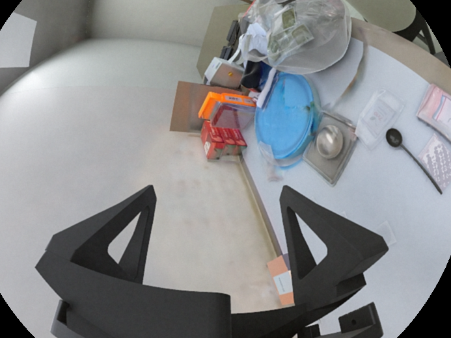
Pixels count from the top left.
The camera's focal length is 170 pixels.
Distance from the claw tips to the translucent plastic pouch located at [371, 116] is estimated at 421 mm.
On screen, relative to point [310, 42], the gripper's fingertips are lower.
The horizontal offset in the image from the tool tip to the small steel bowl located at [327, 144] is 306 mm right.
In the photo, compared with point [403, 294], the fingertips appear higher.
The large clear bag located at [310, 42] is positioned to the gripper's right.
